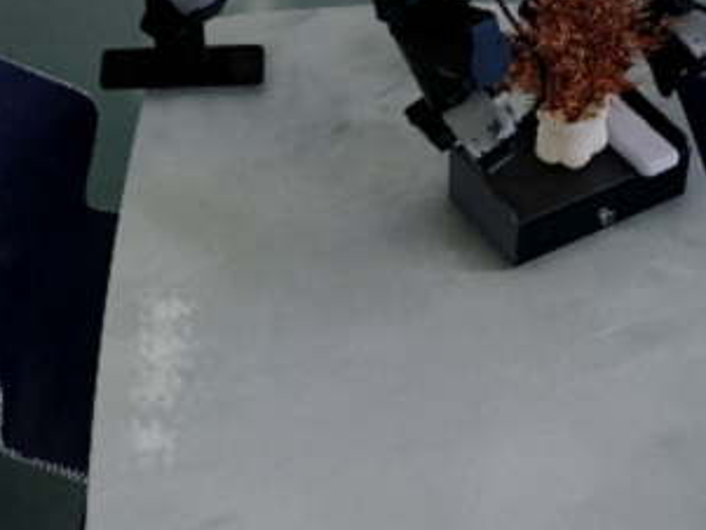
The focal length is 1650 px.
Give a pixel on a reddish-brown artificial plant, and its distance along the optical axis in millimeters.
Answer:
(573, 66), 1686 millimeters

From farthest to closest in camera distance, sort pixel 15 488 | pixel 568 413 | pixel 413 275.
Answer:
1. pixel 15 488
2. pixel 413 275
3. pixel 568 413

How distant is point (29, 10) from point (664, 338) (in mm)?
2029

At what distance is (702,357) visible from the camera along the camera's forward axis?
174.1 centimetres

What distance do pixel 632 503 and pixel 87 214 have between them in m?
0.977

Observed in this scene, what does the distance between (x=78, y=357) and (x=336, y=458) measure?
1.955 feet

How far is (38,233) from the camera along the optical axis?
2185mm

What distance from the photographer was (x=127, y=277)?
185.8 centimetres

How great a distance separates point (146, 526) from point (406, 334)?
13.68 inches

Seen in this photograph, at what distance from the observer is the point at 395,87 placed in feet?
6.812

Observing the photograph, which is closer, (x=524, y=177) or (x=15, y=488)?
(x=524, y=177)

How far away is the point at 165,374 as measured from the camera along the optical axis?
5.763 ft

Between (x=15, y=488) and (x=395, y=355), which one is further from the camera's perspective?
(x=15, y=488)

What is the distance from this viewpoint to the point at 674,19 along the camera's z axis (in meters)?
1.787

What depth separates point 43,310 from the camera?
215.7 centimetres

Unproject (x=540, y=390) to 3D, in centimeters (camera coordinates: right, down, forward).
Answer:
(19.5, 13.1, 171.8)

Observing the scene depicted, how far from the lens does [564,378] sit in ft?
5.670

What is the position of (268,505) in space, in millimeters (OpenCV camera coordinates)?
(-81, 233, 1632)
